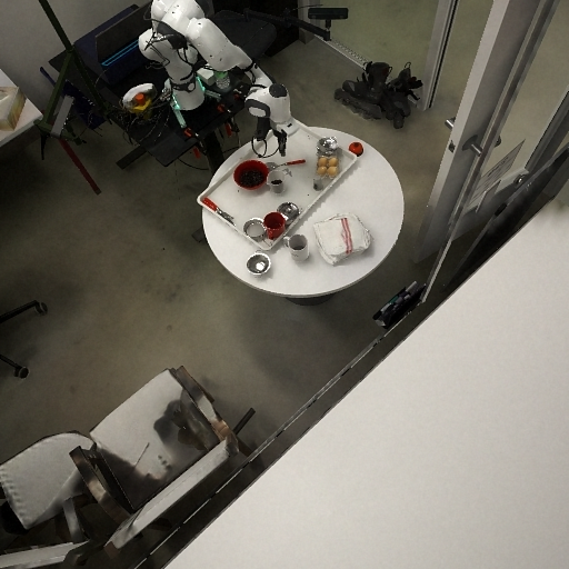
> Next: depth of the spot at x=287, y=396 minus depth of the white folded towel seen at x=333, y=259. [feet]
1.7 ft
> Next: depth of the spot at x=393, y=123 minus depth of the red mug seen at x=273, y=227. [feet]
3.6 ft
> Next: depth of the office chair seen at x=40, y=308 minus depth of the red bowl seen at x=255, y=166. [feet]
1.9 ft
> Next: depth of the spot at x=457, y=82 minus depth of the spot at x=332, y=207. [feet]
4.0 ft
> Next: depth of the spot at x=368, y=137 minus depth of the spot at x=88, y=477. [feet]
4.4 ft
> What's the straight distance from the spot at x=88, y=477 over to the red mug seen at x=273, y=227? [feet]
4.1 ft
> Taking 10 ft as the threshold, is the spot at x=266, y=109 beyond it from the camera? Yes or no?
no
